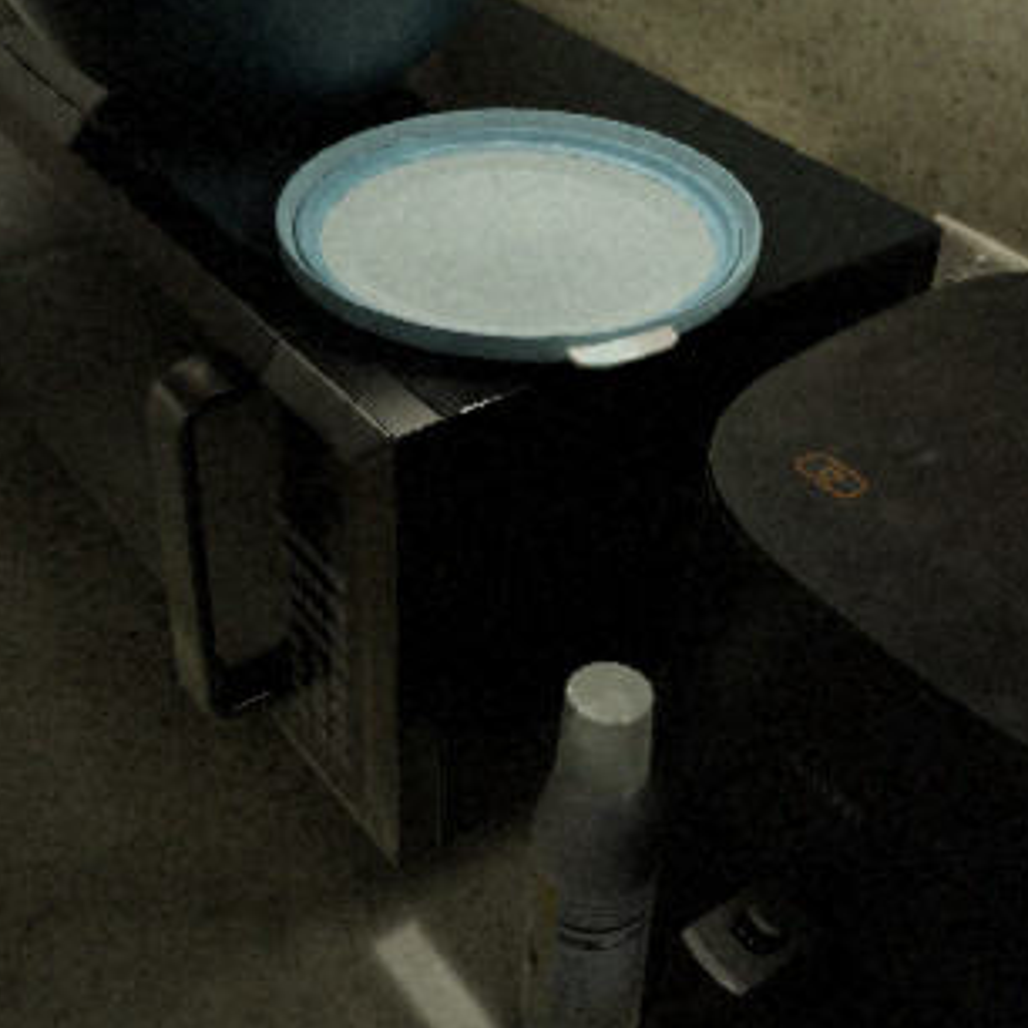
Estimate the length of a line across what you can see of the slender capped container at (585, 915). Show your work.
True size: about 5.1 cm
Opposite edges: (527, 909), (651, 923)
Size in pixels = sqrt((651 - 527)^2 + (923 - 909)^2) = 125 px
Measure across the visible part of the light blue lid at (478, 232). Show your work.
True size: about 22.1 cm
Opposite edges: (276, 218), (758, 253)
Size in pixels = sqrt((758 - 276)^2 + (253 - 218)^2) = 483 px
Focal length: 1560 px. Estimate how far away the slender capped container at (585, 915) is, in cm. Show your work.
Depth = focal length * true size / size in pixels = 1560 * 5.1 / 125 = 63.6 cm
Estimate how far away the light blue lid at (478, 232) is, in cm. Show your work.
Depth = focal length * true size / size in pixels = 1560 * 22.1 / 483 = 71.4 cm
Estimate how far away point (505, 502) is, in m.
0.66
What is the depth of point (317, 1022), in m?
0.70
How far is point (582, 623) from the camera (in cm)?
73.7
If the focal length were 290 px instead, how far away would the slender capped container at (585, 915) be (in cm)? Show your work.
Depth = focal length * true size / size in pixels = 290 * 5.1 / 125 = 11.8 cm
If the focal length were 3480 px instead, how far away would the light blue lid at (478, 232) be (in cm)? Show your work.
Depth = focal length * true size / size in pixels = 3480 * 22.1 / 483 = 159.2 cm
